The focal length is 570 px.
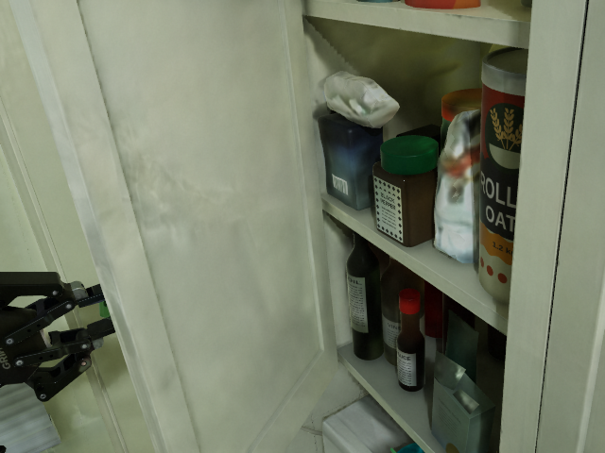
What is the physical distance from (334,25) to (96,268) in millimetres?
477

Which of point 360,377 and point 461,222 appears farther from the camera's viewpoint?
point 360,377

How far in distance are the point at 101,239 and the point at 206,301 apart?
0.605ft

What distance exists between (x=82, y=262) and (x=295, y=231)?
11.47 inches

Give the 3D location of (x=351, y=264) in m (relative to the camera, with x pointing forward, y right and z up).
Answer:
(0.911, 0.077, -0.061)

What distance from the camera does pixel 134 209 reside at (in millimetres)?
528

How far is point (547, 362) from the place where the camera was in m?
0.511

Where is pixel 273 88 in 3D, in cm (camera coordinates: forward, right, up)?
(71.5, -3.6, 17.2)

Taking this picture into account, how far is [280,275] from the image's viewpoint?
0.790m

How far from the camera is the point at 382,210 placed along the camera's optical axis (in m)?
0.735

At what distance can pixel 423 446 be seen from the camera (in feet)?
2.724

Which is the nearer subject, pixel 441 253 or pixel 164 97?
pixel 164 97

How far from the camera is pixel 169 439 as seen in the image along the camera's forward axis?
606mm

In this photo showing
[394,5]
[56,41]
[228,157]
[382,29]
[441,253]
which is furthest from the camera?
[382,29]

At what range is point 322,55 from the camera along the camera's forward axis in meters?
0.798

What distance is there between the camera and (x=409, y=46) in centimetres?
86.1

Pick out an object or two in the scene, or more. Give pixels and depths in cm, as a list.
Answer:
- crumpled bag [344,95]: 76.4 cm
- sauce bottle [409,336]: 86.8 cm

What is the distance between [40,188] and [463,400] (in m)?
0.598
